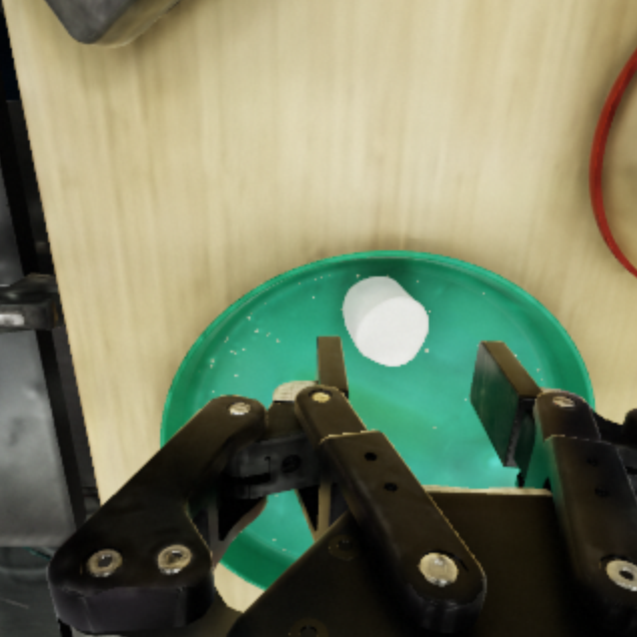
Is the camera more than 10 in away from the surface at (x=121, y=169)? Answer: Nope.
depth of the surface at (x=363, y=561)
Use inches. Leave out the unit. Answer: 3.2
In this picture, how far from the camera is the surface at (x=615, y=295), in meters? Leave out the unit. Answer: 0.232
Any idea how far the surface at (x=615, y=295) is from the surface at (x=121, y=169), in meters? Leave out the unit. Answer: 0.203
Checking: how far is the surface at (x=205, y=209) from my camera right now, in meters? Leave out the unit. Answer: 0.214
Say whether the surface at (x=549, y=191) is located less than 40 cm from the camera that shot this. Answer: Yep.
